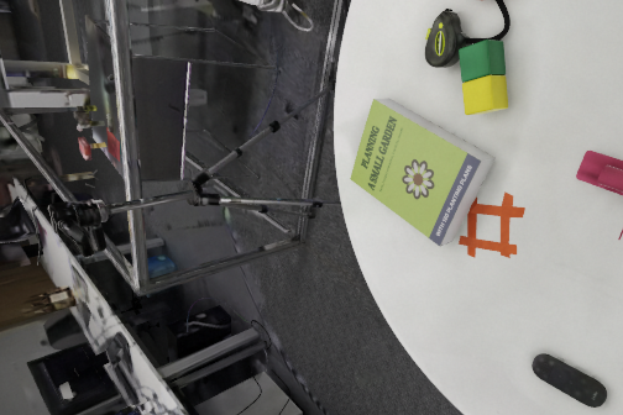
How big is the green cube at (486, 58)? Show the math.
Physical size ≈ 6.6 cm
Edge pixels: (460, 64), (504, 55)
Size in pixels = sqrt((504 - 460)^2 + (64 - 55)^2) = 45 px
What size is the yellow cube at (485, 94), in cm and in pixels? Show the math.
Physical size ≈ 6.6 cm
Edge pixels: (463, 97), (506, 92)
Size in pixels = sqrt((506 - 463)^2 + (97 - 92)^2) = 43 px
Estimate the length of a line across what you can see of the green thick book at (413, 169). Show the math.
Physical size ≈ 18.1 cm
Edge pixels: (391, 209), (437, 126)
Size in pixels = sqrt((437 - 391)^2 + (209 - 126)^2) = 95 px
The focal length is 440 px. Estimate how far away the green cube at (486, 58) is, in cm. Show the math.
Depth = focal length * physical size / size in pixels = 440 * 6.6 / 45 = 64.5 cm
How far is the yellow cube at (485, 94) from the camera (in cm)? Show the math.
Depth = focal length * physical size / size in pixels = 440 * 6.6 / 43 = 67.5 cm
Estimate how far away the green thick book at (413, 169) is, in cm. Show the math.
Depth = focal length * physical size / size in pixels = 440 * 18.1 / 95 = 83.8 cm
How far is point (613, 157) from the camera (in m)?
0.617
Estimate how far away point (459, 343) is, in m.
0.900
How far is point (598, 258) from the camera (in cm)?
66.5
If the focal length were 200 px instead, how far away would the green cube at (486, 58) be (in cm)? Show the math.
Depth = focal length * physical size / size in pixels = 200 * 6.6 / 45 = 29.3 cm
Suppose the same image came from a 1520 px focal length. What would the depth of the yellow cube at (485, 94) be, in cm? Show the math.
Depth = focal length * physical size / size in pixels = 1520 * 6.6 / 43 = 233.3 cm
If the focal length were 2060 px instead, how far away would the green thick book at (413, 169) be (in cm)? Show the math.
Depth = focal length * physical size / size in pixels = 2060 * 18.1 / 95 = 392.5 cm
